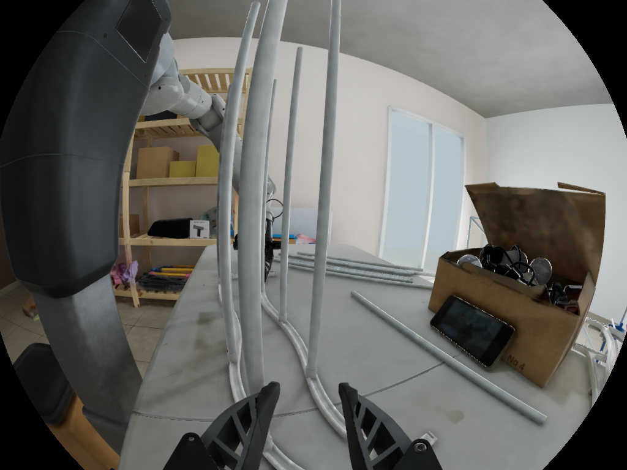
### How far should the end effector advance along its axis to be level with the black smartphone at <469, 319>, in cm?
20.1 centimetres

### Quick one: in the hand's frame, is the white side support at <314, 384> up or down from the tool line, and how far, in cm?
10.0 centimetres down

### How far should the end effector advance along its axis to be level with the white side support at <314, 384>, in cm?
11.9 centimetres

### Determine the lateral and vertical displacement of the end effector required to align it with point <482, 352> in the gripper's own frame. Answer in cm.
27.8 centimetres right, then 10.5 centimetres down

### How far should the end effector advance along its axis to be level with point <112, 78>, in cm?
3.4 centimetres

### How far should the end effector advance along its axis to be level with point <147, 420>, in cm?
1.5 centimetres

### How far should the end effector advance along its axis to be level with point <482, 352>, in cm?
13.6 centimetres

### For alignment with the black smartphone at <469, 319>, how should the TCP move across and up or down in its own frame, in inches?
11.2 inches right, then 2.8 inches down

